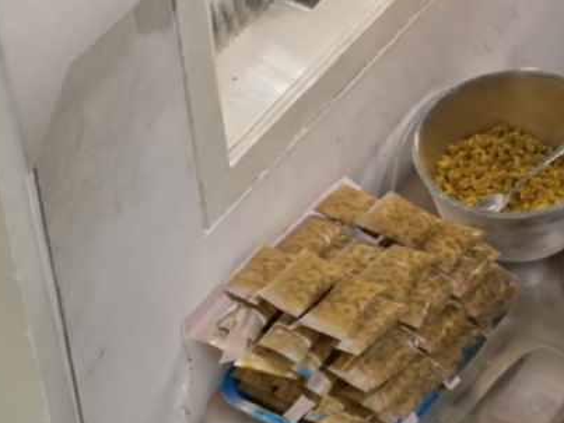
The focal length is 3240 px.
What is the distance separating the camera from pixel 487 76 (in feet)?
11.091

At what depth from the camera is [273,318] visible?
3181 mm

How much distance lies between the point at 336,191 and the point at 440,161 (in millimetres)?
155

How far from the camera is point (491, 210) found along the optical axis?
333.7 centimetres

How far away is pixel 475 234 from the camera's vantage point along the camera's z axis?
3220 millimetres

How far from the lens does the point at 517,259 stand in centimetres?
332.4

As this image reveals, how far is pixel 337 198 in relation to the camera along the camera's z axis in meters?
3.269

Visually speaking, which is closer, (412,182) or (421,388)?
(421,388)

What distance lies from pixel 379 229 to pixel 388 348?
14.0cm

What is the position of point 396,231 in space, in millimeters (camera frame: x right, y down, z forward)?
(114, 20, 3216)

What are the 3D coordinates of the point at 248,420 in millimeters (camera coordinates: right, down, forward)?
(-33, 208, 3230)

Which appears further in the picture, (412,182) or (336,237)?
(412,182)

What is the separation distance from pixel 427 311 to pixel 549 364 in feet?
0.457

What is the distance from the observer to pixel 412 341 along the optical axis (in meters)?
3.152

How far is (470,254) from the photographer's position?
321.9 centimetres

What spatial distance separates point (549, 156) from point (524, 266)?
117 mm
